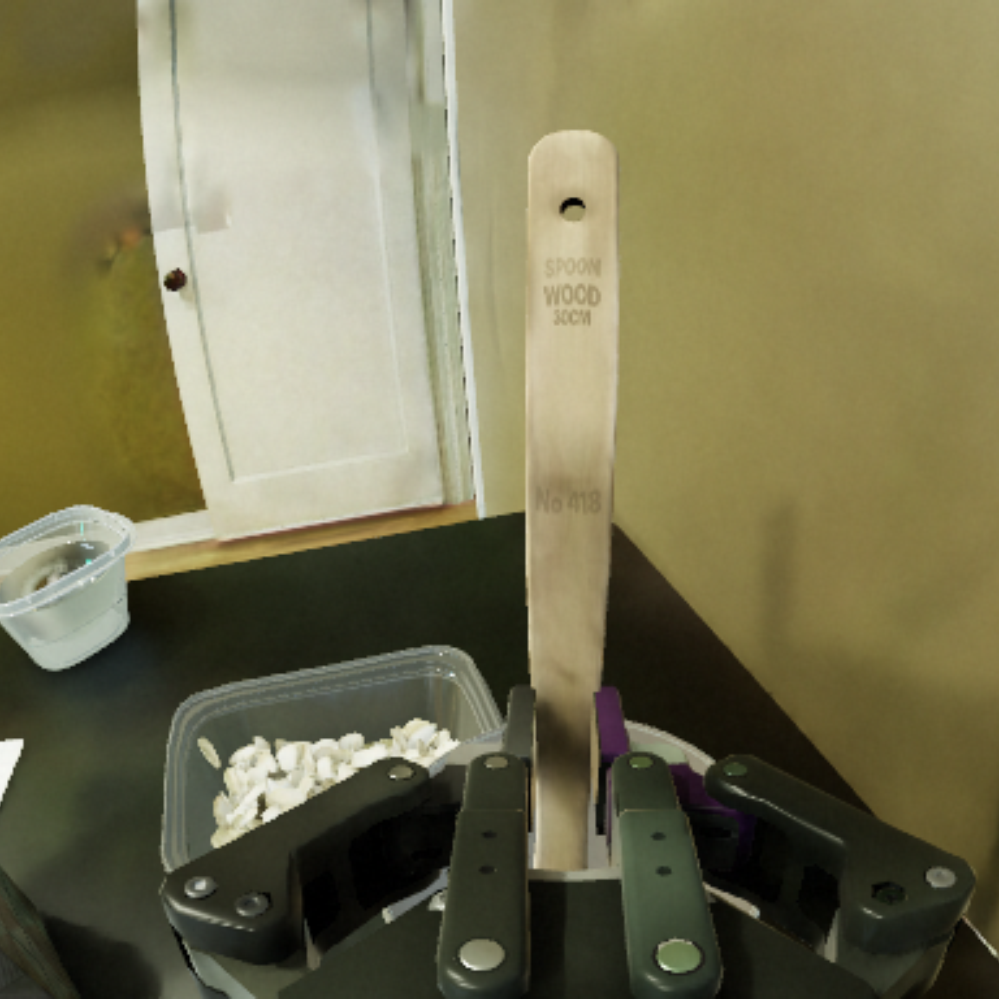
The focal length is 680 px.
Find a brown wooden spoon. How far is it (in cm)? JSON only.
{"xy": [565, 417], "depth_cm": 15.8}
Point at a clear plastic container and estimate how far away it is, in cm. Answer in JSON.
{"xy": [58, 636], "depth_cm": 44.8}
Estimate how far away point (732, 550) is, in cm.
47.6
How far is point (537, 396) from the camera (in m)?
0.158
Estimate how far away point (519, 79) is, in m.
0.744
